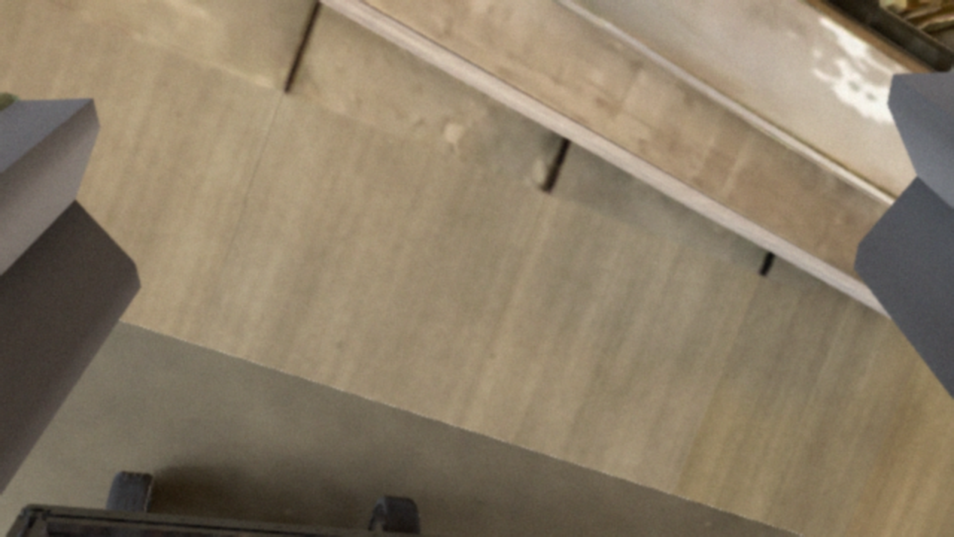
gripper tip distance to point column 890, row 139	0.271 m.
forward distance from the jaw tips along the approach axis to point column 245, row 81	0.220 m.
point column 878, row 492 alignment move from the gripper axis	0.192 m right; 0.265 m down.
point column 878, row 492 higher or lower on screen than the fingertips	Lower.
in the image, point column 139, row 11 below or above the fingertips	Above.
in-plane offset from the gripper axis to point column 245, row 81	0.089 m left; 0.061 m down.
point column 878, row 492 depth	0.423 m.
